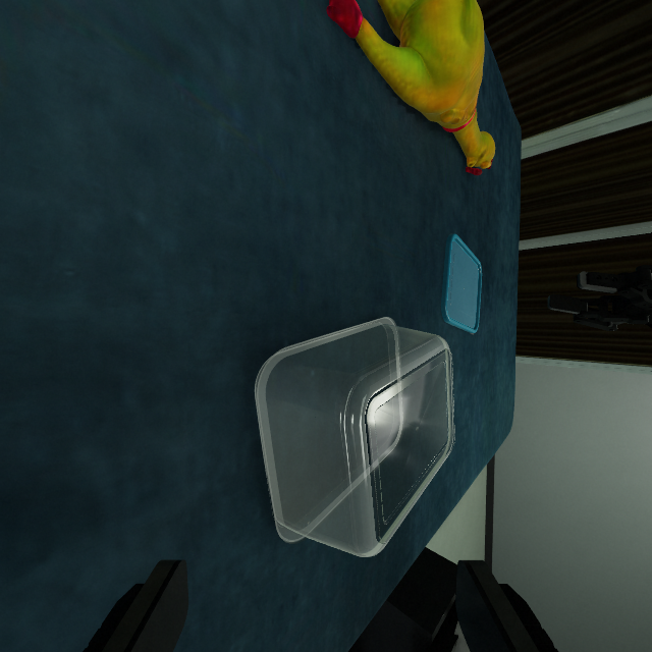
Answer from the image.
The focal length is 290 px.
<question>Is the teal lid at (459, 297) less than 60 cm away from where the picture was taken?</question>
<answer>Yes.</answer>
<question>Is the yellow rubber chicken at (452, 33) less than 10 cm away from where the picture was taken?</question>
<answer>No.</answer>
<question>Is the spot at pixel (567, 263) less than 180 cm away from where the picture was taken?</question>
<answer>Yes.</answer>
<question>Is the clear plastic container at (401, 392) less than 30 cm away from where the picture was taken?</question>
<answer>Yes.</answer>
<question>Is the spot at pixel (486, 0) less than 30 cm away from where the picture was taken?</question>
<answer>No.</answer>
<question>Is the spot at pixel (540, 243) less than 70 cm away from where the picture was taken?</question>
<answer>No.</answer>
